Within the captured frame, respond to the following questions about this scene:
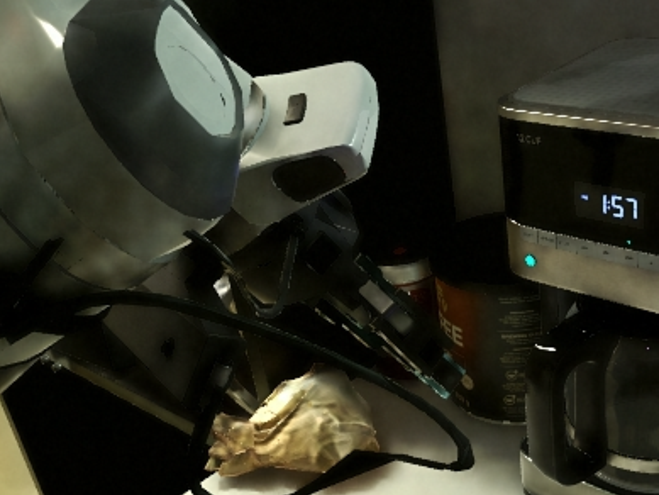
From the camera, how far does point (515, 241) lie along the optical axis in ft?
2.25

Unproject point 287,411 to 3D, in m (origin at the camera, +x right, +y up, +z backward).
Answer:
(-0.041, -0.159, -0.881)

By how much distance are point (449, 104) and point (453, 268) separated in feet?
0.86

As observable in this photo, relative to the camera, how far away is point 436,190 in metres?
1.08

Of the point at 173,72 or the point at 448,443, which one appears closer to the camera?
the point at 173,72

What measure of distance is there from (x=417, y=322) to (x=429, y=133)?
0.59m

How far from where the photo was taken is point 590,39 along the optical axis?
34.89 inches

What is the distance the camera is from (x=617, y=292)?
63.3 centimetres

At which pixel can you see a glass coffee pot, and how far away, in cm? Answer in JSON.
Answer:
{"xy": [637, 368], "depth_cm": 66.0}

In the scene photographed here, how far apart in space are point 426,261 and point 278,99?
0.52 meters

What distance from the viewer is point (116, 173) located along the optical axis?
31.1 centimetres

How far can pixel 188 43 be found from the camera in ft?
1.18

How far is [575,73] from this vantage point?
26.93 inches

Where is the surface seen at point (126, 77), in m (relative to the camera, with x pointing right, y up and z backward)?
(-0.068, 0.057, -0.315)

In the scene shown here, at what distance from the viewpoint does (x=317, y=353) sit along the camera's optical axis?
1.176 feet

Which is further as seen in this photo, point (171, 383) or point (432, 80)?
point (432, 80)

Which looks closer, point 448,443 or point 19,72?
point 19,72

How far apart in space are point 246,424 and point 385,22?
0.44 meters
